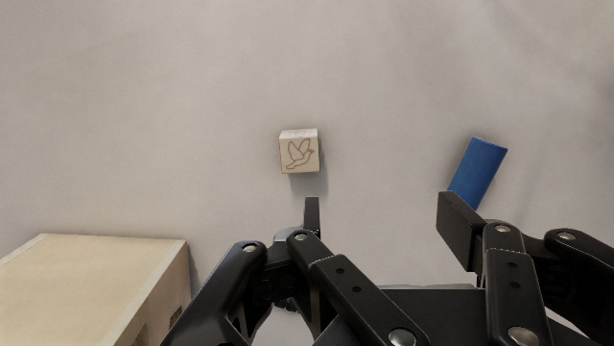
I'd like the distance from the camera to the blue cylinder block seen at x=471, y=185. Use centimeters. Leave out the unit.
26.8
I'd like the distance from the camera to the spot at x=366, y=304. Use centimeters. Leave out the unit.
8.1
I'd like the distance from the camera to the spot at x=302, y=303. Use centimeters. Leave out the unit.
12.1
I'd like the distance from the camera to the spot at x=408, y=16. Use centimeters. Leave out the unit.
25.4
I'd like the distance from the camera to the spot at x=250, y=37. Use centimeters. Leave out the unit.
26.0
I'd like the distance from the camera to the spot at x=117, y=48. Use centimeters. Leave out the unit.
26.4
